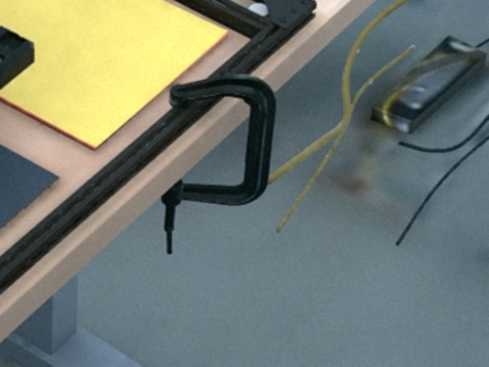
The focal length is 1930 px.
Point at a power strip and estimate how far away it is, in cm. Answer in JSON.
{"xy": [398, 103], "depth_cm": 314.6}
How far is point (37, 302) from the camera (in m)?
1.752
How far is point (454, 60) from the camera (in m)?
3.240
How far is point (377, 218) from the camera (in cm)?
298.1
